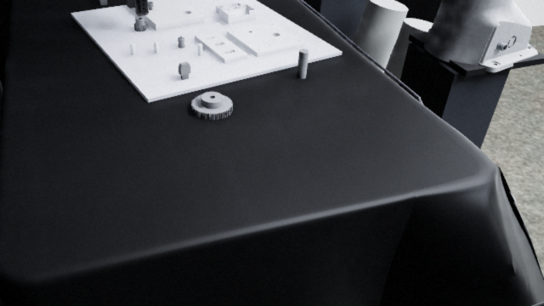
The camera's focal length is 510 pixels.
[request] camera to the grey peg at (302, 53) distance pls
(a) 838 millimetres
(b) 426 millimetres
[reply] a
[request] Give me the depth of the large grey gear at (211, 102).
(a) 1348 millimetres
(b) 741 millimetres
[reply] b
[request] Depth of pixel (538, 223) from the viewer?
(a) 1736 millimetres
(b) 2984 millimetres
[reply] a
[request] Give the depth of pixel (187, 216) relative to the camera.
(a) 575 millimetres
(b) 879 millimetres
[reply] a
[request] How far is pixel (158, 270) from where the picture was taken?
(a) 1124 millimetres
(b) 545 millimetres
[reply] b
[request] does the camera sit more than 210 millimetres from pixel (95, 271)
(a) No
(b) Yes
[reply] b
